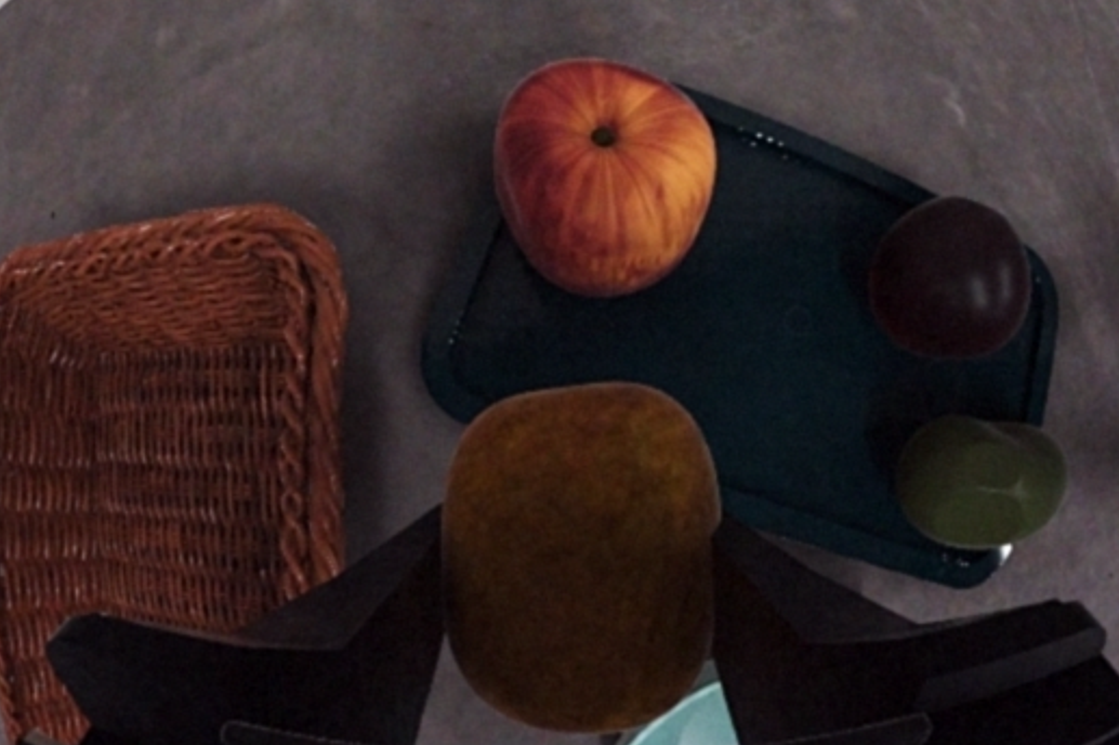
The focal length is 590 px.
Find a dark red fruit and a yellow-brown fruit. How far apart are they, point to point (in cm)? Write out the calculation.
Dark red fruit: pixel (942, 280), depth ≈ 16.5 cm
Yellow-brown fruit: pixel (626, 624), depth ≈ 8.9 cm
Offset in the image plane ≈ 13.5 cm
Depth offset = 16.5 - 8.9 = 7.6 cm
Distance = √(offset in the image plane² + depth offset²) = √(13.5² + 7.6²) = 15.5 cm
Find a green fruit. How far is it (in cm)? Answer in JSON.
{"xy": [1001, 486], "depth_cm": 15.5}
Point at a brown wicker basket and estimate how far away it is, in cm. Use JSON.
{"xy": [195, 280], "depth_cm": 18.4}
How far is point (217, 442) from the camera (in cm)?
21.6
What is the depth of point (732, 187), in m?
0.230
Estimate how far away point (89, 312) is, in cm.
20.1
